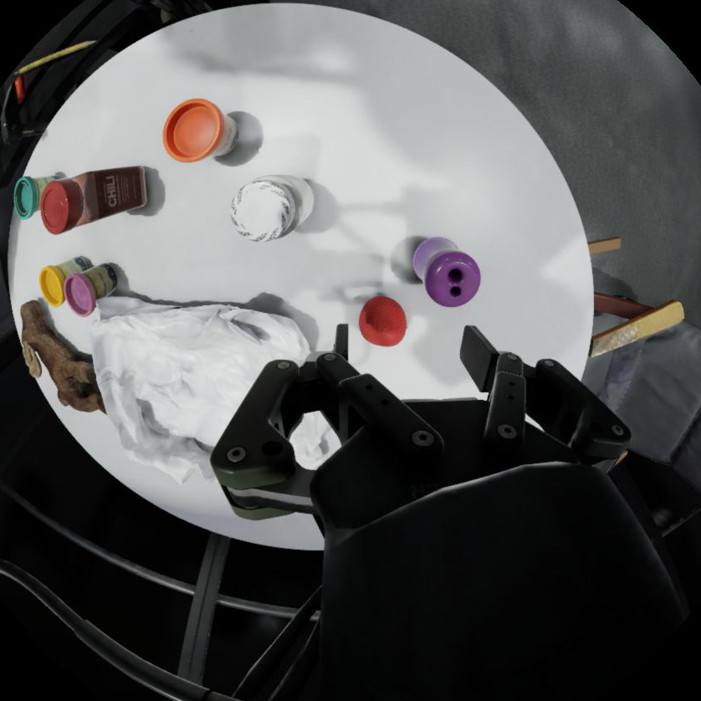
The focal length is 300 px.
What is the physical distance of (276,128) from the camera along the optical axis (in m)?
0.197

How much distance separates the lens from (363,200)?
23.3 centimetres

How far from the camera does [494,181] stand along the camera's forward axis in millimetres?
217

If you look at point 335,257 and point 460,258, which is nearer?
point 460,258

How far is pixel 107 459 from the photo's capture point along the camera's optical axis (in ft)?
1.625

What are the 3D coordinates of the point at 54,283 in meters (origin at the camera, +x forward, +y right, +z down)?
(0.218, -0.342, -0.075)

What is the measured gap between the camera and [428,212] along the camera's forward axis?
0.237m

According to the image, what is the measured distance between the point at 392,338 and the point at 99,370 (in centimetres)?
35.3

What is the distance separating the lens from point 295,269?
0.884 ft

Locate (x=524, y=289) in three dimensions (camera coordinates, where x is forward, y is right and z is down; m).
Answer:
(0.272, 0.183, -0.063)

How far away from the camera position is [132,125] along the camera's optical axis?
0.179 metres

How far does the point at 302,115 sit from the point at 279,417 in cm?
23.7

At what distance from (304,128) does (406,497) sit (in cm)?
26.2

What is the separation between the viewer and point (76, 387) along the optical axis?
12.94 inches

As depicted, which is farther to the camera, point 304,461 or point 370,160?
point 304,461

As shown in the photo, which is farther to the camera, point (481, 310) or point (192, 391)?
point (192, 391)

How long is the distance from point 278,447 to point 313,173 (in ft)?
0.742
